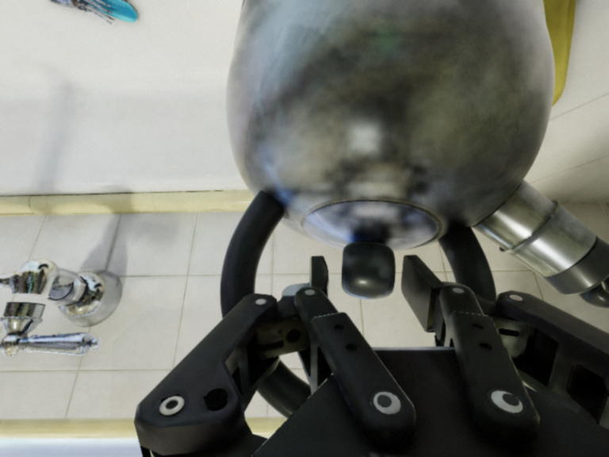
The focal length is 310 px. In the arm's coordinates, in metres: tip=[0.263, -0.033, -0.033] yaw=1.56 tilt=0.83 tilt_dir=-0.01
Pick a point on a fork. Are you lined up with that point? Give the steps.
Fork: pixel (66, 4)
Going straight down, the gripper lands at: (360, 254)
Offset right in the picture ~ -0.298 m
Offset up in the picture ~ -0.041 m, after correcting for the viewing angle (in raw pixels, the point is above the landing spot)
Picture right, in the arm's axes = (cos(yaw), sin(yaw)) = (cos(1.56), sin(1.56)) = (0.011, 1.000)
Picture up, in the arm's axes = (-sin(yaw), cos(yaw)) = (-1.000, 0.011)
Move = offset right * picture right + offset up * picture up = -0.298 * (0.011, 1.000) + (-0.041) * (-1.000, 0.011) = (0.038, -0.298) m
Target = tip + move = (0.263, -0.033) + (0.038, -0.298) = (0.301, -0.331) m
Distance to move = sqrt(0.038**2 + (-0.298)**2) = 0.300 m
Lined up (within 0.02 m)? 0.300 >= 0.02, so no
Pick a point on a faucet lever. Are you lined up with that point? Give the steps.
Faucet lever: pixel (62, 345)
Going straight down, the gripper lands at: (360, 254)
Offset right in the picture ~ -0.251 m
Offset up in the picture ~ -0.133 m
Picture right, in the arm's axes = (cos(yaw), sin(yaw)) = (cos(1.56), sin(1.56)) = (0.011, 1.000)
Picture up, in the arm's axes = (-sin(yaw), cos(yaw)) = (-1.000, 0.011)
Move = offset right * picture right + offset up * picture up = -0.251 * (0.011, 1.000) + (-0.133) * (-1.000, 0.011) = (0.130, -0.252) m
Target = tip + move = (0.263, -0.033) + (0.130, -0.252) = (0.393, -0.285) m
Distance to move = sqrt(0.130**2 + (-0.252)**2) = 0.284 m
Lined up (within 0.02 m)? 0.284 >= 0.02, so no
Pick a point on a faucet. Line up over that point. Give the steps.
Faucet: pixel (35, 286)
Going straight down, the gripper lands at: (360, 254)
Offset right in the picture ~ -0.289 m
Offset up in the picture ~ -0.124 m
Picture right, in the arm's axes = (cos(yaw), sin(yaw)) = (cos(1.56), sin(1.56)) = (0.011, 1.000)
Picture up, in the arm's axes = (-sin(yaw), cos(yaw)) = (-1.000, 0.011)
Move = offset right * picture right + offset up * picture up = -0.289 * (0.011, 1.000) + (-0.124) * (-1.000, 0.011) = (0.121, -0.290) m
Target = tip + move = (0.263, -0.033) + (0.121, -0.290) = (0.384, -0.323) m
Distance to move = sqrt(0.121**2 + (-0.290)**2) = 0.314 m
Lined up before moving (within 0.02 m)? 0.314 >= 0.02, so no
